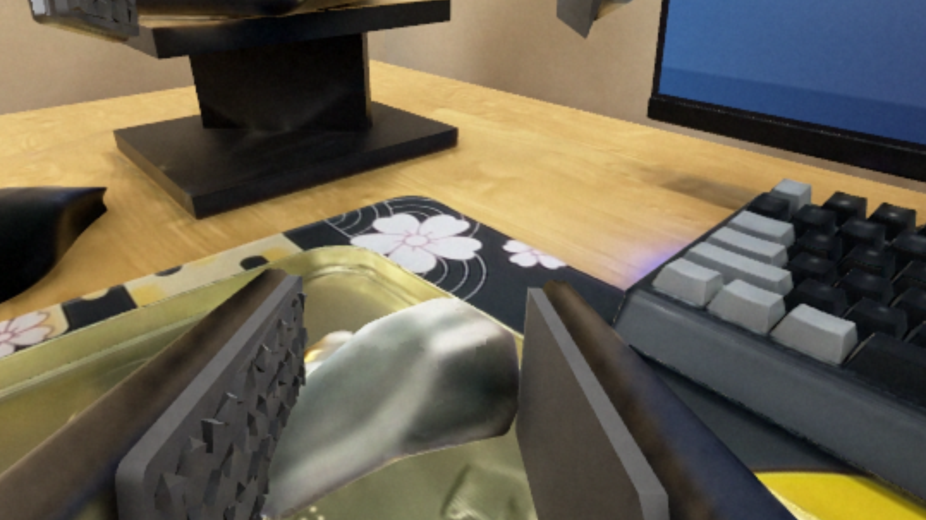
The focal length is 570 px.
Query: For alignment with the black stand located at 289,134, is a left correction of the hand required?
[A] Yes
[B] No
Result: A
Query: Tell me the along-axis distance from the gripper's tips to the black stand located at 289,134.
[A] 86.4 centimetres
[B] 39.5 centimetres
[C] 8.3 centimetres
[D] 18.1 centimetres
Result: B
